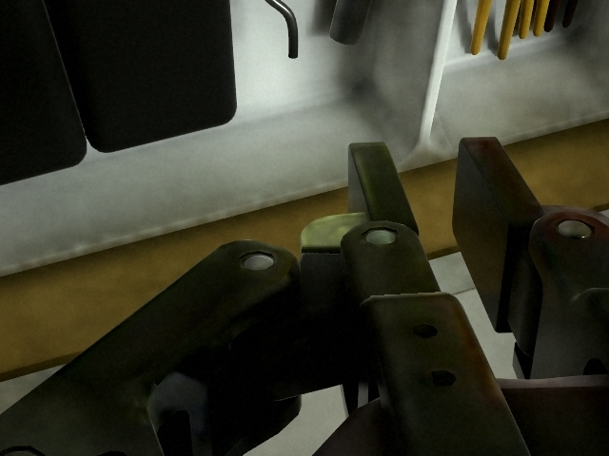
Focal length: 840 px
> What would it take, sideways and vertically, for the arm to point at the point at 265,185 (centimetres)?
left: 2.8 centimetres / down: 6.1 centimetres
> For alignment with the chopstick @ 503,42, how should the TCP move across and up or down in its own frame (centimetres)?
right: 6.4 centimetres / down: 2.0 centimetres
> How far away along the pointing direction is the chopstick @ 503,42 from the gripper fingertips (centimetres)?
about 16.7 centimetres
